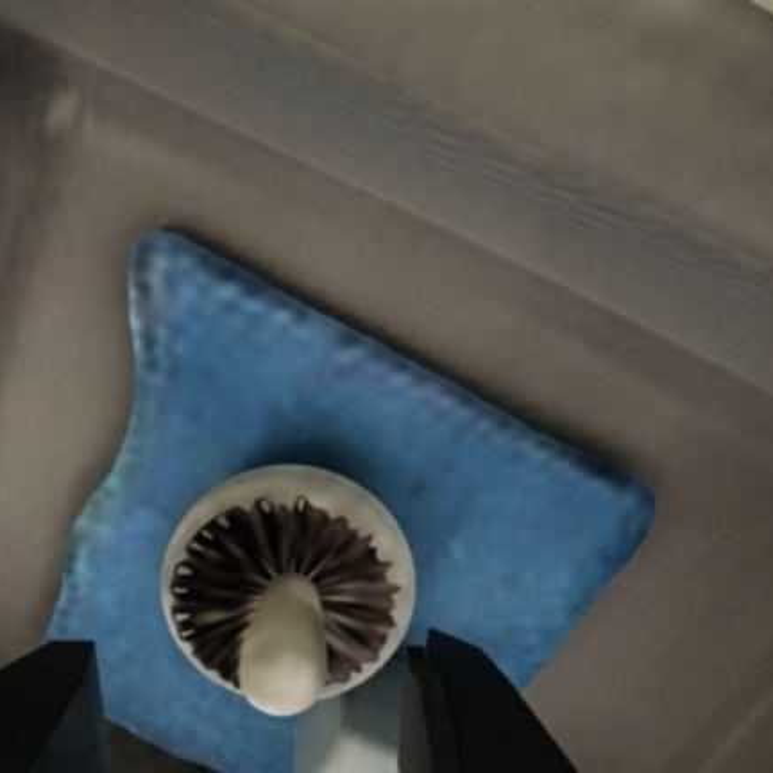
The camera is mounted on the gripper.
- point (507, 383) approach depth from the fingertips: 4.7 centimetres.
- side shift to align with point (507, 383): 4.7 centimetres to the right.
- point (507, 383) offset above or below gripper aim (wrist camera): 3.1 centimetres up.
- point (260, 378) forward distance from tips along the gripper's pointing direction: 4.1 centimetres.
